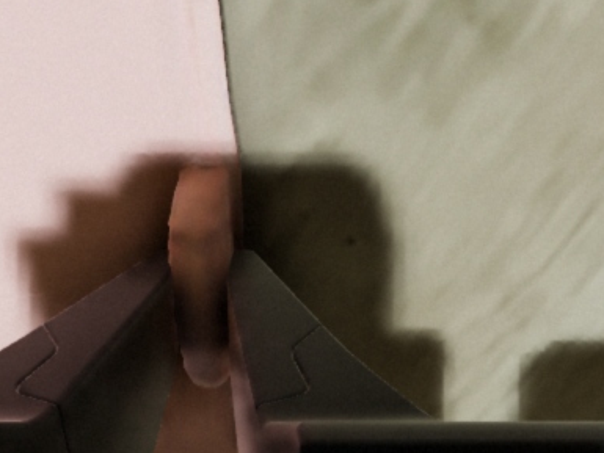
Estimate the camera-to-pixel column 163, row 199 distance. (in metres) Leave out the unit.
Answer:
0.096
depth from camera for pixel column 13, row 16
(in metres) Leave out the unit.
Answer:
0.081
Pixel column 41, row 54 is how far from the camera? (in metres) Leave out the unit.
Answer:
0.084
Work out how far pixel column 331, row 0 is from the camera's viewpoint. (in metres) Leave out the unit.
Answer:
0.088
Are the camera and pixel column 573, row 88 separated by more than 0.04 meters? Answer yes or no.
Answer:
Yes
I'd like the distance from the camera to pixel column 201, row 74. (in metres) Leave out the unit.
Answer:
0.086
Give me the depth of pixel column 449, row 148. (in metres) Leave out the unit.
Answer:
0.100
